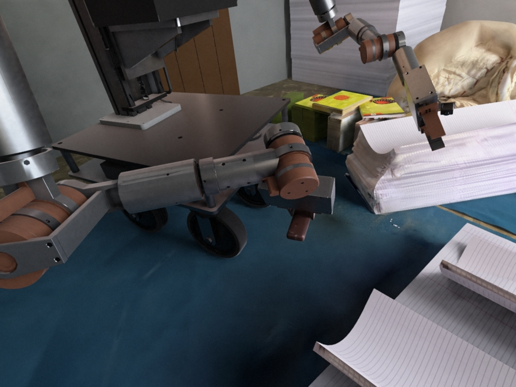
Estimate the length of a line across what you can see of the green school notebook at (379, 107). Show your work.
True span ≈ 17.3 cm
Edges: (359, 109), (399, 106)
Span in pixels = √((399 - 359)² + (109 - 106)²) = 40 px
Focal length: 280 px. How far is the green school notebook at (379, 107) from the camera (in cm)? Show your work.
Depth = focal length · true span / span in pixels = 280 · 17.3 / 40 = 121.1 cm
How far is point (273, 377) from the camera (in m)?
0.587
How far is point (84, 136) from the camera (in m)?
0.785
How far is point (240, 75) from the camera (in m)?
2.158
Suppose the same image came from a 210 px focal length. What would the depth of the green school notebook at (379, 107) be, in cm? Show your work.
Depth = focal length · true span / span in pixels = 210 · 17.3 / 40 = 90.8 cm
